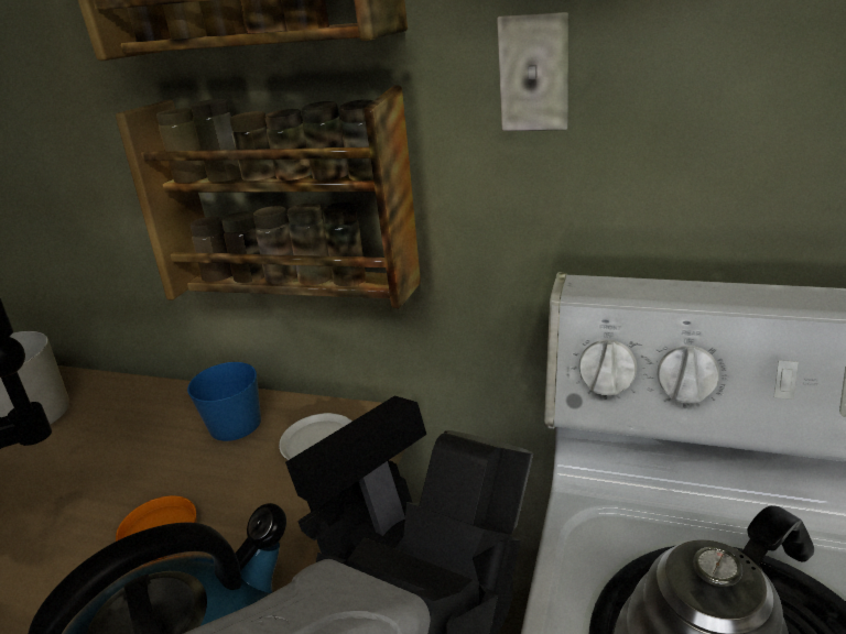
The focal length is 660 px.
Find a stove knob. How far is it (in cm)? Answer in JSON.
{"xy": [692, 378], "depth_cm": 59.4}
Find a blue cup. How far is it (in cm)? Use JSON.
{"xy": [235, 382], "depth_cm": 94.3}
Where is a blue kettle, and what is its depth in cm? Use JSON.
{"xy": [236, 575], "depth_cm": 56.2}
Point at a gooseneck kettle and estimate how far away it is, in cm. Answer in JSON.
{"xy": [781, 522], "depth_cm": 53.7}
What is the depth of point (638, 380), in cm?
63.6
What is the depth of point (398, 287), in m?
0.758
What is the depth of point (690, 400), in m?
0.600
